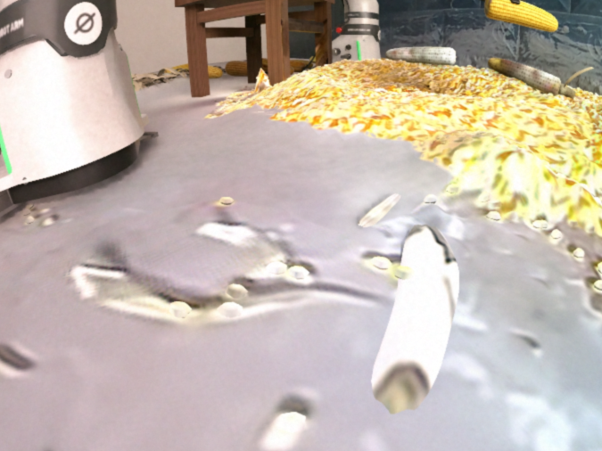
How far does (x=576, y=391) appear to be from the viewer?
7.3 centimetres

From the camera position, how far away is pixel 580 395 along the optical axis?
0.072 meters

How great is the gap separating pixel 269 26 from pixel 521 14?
20.13 inches

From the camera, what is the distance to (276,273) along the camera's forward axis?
141 mm

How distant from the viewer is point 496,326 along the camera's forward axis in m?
0.106

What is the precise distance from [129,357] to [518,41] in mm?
1298

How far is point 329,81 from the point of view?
42.1 centimetres

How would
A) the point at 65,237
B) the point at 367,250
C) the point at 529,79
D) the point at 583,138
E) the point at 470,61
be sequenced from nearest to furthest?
the point at 367,250
the point at 65,237
the point at 583,138
the point at 529,79
the point at 470,61

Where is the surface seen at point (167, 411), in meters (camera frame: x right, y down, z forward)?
(-0.042, 0.058, 0.085)

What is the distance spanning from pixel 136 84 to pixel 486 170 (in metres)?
1.191

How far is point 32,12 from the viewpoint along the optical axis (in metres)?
0.139

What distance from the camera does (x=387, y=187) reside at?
0.706ft

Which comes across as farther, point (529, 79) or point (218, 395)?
point (529, 79)

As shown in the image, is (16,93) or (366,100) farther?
(366,100)

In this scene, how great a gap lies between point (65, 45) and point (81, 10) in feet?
0.095

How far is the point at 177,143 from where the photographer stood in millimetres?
341

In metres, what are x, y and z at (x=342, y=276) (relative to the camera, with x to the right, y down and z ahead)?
(0.018, 0.022, 0.139)
